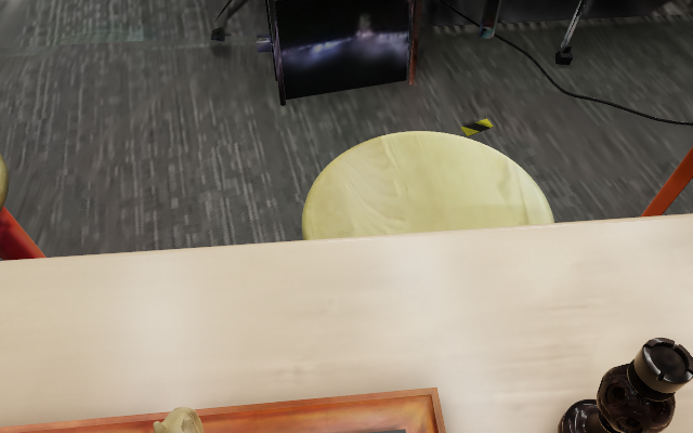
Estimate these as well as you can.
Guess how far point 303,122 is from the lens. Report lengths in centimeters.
188 centimeters
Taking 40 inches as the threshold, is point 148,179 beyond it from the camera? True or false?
true
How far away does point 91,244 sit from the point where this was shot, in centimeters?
156 centimeters
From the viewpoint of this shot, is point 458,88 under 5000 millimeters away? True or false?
true
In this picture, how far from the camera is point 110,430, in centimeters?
23 centimeters
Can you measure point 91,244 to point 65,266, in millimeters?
1380 millimeters
